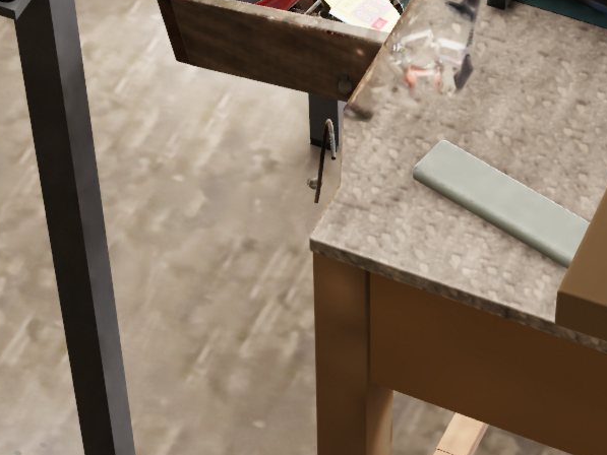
From where the picture was taken, point [385, 408] is about 218 centimeters away.
From where the picture was taken, point [217, 20] is about 227 centimeters away.
From where the picture was taken, point [327, 43] is about 221 centimeters away.
From where the picture was taken, point [350, 386] is about 210 centimeters away.
